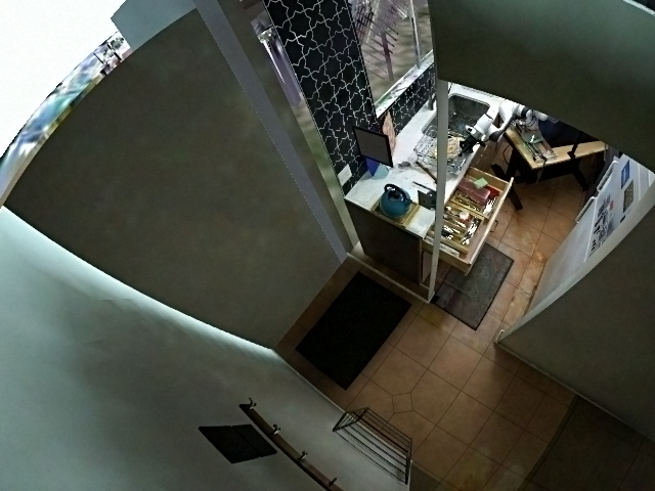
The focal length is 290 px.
Give me the depth of the blue kettle near column 386, row 206. [cm]
180
Camera distance of the cutlery trays near column 453, row 199 (cm)?
199
Depth of the drawer near column 470, row 260 from the viewer (cm)?
165
Out of point column 446, row 43 and the cutlery tray near column 451, row 242, which is closer in?
point column 446, row 43
Determine the distance from point column 334, row 446 to the cutlery trays near column 453, row 199. [cm]
179
How far is point column 499, row 387 from where the picture was taken (cm)?
192
Give me the range from the camera to point column 334, row 446. [cm]
128
